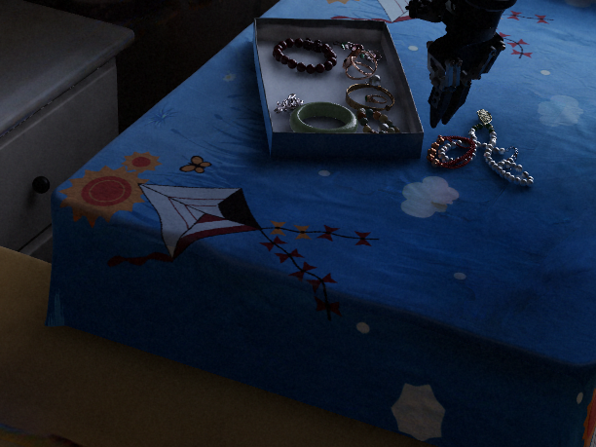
The distance between the lens and the green jade bangle at (334, 110) is 1.83 m.
The spot at pixel (364, 51) is at a depth of 1.93 m.
The Euclidean distance from the green jade bangle at (334, 110) to the dark red bead bracelet at (317, 47) measures 0.17 m.
